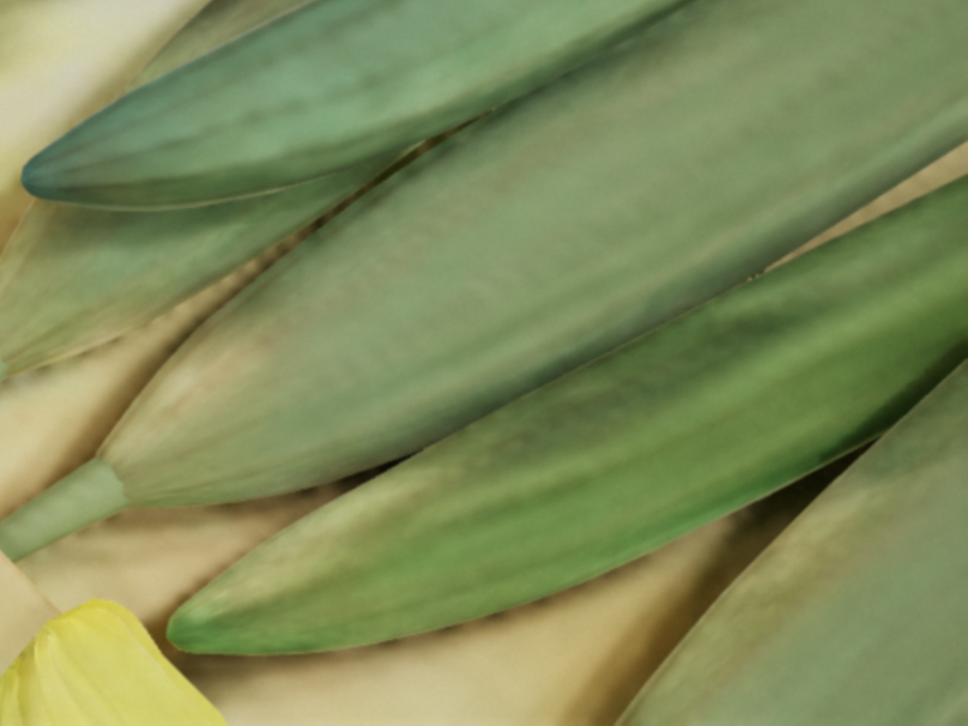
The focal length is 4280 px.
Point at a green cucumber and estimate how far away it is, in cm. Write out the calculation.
Location: (834, 325)
Edge pixels: (554, 381), (644, 555)
Span in pixels = sqrt((644 - 554)**2 + (555 - 381)**2) = 196 px
Actual span ~ 3.2 cm
Depth = focal length * actual span / span in pixels = 4280 * 3.2 / 196 = 69.9 cm
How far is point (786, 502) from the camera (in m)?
0.735
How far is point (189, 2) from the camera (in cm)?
77.6
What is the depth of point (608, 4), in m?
0.716
